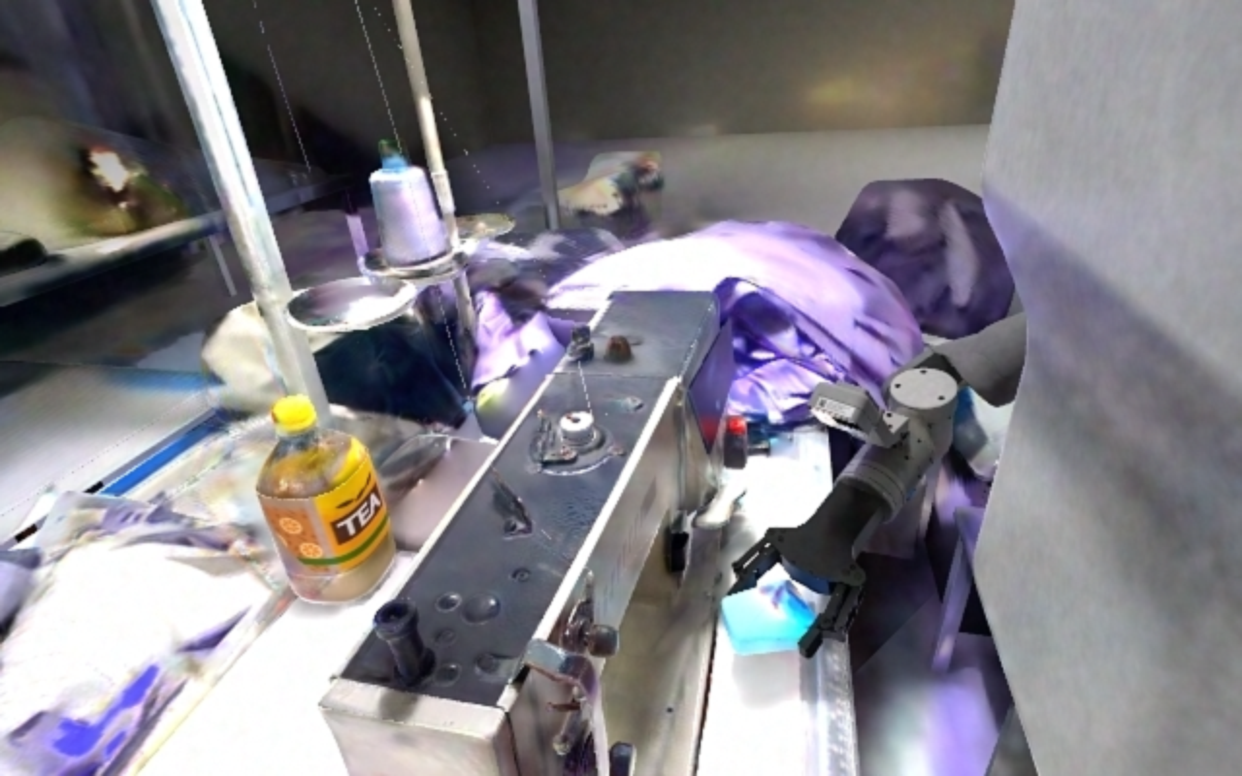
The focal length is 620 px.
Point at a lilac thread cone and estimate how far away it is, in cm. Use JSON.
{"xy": [394, 218], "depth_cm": 67.0}
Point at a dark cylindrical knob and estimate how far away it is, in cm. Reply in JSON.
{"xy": [400, 635], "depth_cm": 24.8}
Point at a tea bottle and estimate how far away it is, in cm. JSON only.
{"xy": [332, 491], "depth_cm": 54.2}
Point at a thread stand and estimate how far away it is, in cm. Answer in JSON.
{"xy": [381, 301], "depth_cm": 62.8}
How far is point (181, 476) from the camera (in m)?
0.875
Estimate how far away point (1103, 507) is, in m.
0.176
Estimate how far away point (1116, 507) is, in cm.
16.9
